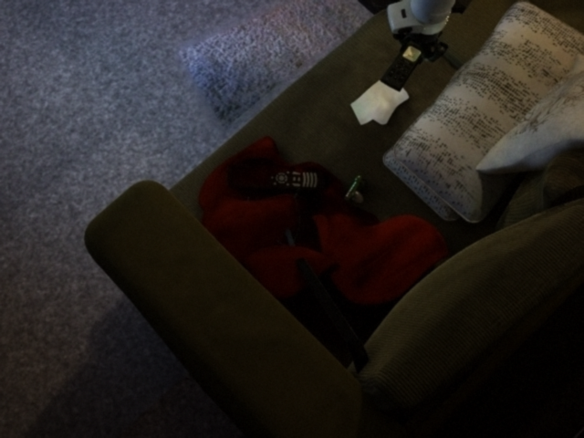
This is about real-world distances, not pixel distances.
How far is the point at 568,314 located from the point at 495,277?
0.65 meters

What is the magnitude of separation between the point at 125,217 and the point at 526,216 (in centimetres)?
87.1

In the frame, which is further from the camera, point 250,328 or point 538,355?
point 538,355

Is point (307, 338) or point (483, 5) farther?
point (483, 5)

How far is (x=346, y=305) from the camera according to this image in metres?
2.12

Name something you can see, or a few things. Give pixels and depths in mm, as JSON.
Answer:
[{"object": "white cushion", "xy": [552, 120], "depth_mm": 1920}, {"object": "black remote control", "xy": [399, 72], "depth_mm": 2162}, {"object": "small green toy", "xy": [358, 180], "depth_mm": 2214}, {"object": "white paper", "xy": [377, 105], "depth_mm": 2337}]

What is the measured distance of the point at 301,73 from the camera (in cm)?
283.4

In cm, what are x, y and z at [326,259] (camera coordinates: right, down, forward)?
(7.4, 8.8, 200.0)

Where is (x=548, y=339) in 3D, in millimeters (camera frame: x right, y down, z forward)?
(621, 292, 2231)

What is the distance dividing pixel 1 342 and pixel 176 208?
89.8 centimetres

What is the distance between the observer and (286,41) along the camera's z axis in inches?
113.34

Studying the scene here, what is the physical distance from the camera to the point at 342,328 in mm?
1811

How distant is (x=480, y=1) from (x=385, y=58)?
302 mm

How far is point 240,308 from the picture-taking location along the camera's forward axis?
1.80 meters

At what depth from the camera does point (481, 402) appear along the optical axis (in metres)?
2.18

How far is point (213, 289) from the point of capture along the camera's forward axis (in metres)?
1.83

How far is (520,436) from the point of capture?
7.925 ft

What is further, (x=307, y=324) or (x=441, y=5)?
(x=307, y=324)
